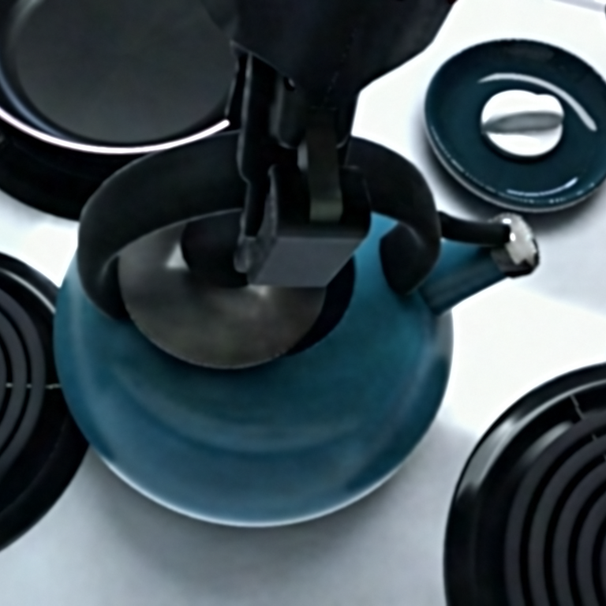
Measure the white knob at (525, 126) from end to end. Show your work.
Physical size ≈ 5.1 cm
Edge pixels: (481, 119), (560, 132)
Apparent size = sqrt((560 - 481)^2 + (132 - 119)^2) = 80 px
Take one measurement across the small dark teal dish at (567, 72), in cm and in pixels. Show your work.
Physical size ≈ 12.8 cm
Edge pixels: (455, 52), (594, 191)
Apparent size = sqrt((594 - 455)^2 + (191 - 52)^2) = 197 px
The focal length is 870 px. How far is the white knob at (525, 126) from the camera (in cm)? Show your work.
Depth = focal length * physical size / apparent size = 870 * 5.1 / 80 = 55.5 cm
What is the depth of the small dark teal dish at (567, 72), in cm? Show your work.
Depth = focal length * physical size / apparent size = 870 * 12.8 / 197 = 56.5 cm
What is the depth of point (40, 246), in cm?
51.8
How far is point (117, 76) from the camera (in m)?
0.558
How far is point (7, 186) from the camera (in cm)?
53.2
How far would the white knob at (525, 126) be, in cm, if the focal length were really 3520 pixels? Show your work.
Depth = focal length * physical size / apparent size = 3520 * 5.1 / 80 = 224.4 cm
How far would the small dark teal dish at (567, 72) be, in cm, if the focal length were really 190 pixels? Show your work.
Depth = focal length * physical size / apparent size = 190 * 12.8 / 197 = 12.3 cm
